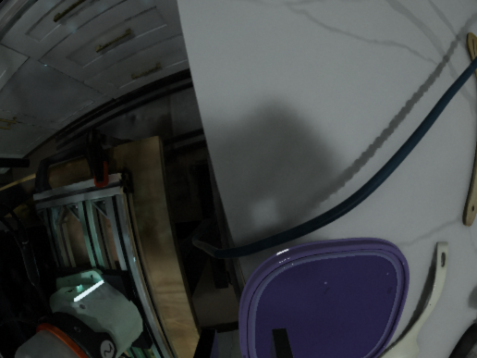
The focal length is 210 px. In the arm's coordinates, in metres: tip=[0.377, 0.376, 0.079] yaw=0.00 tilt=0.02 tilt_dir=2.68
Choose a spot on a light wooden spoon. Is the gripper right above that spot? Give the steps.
Light wooden spoon: pixel (473, 197)
Where the gripper would land: (245, 286)
Offset right in the picture ≈ 0.257 m
Offset up in the picture ≈ 0.069 m
Picture right, in the arm's axes = (cos(yaw), sin(yaw)) = (cos(0.00), sin(0.00)) = (1.000, 0.000)
Picture up, in the arm's axes = (-sin(yaw), cos(yaw)) = (0.000, 1.000)
Move = offset right * picture right + offset up * picture up = 0.257 * (1.000, 0.000) + 0.069 * (0.000, 1.000) = (0.257, 0.069) m
Goal = tip + move = (0.377, 0.376) + (0.257, 0.069) = (0.634, 0.445) m
Distance to move = sqrt(0.257^2 + 0.069^2) = 0.266 m
Lined up (within 0.02 m)? 0.266 >= 0.02, so no
